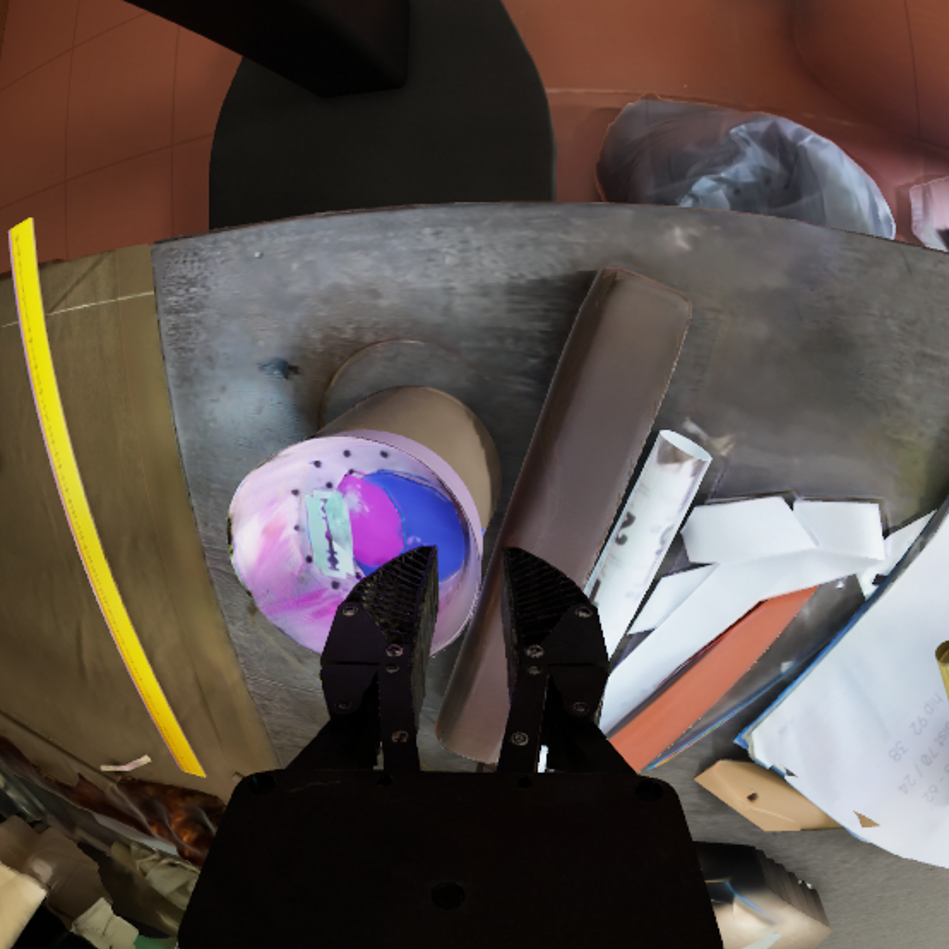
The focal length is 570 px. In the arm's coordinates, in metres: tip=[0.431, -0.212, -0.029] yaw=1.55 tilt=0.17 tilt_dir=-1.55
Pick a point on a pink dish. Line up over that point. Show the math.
Pink dish: pixel (276, 533)
Spot straight below the gripper: (473, 566)
Error right in the image ≈ -0.094 m
Error up in the image ≈ -0.002 m
Image right, in the arm's axes = (cos(yaw), sin(yaw)) = (cos(1.55), sin(1.55)) = (0.021, 1.000)
Image up, in the arm's axes = (-sin(yaw), cos(yaw)) = (-1.000, 0.021)
Move = error right × image right + error up × image up = -0.094 × (0.021, 1.000) + (-0.002) × (-1.000, 0.021) = (0.000, -0.094) m
Goal = tip + move = (0.431, -0.212) + (0.000, -0.094) = (0.431, -0.306) m
Length of the move = √(0.000² + (-0.094)²) = 0.094 m
Lined up already (within 0.02 m)? 0.094 ≥ 0.02, so no
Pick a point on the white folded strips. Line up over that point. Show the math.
White folded strips: pixel (732, 535)
Spot straight below the gripper: (473, 566)
Error right in the image ≈ 0.119 m
Error up in the image ≈ -0.014 m (measured in the arm's xy plane; from this camera angle, the point appears above the landing spot)
Image right, in the arm's axes = (cos(yaw), sin(yaw)) = (cos(1.55), sin(1.55)) = (0.021, 1.000)
Image up, in the arm's axes = (-sin(yaw), cos(yaw)) = (-1.000, 0.021)
Move = error right × image right + error up × image up = 0.119 × (0.021, 1.000) + (-0.014) × (-1.000, 0.021) = (0.016, 0.119) m
Goal = tip + move = (0.431, -0.212) + (0.016, 0.119) = (0.447, -0.093) m
Length of the move = √(0.016² + 0.119²) = 0.120 m
Lined up already (within 0.02 m)? 0.120 ≥ 0.02, so no
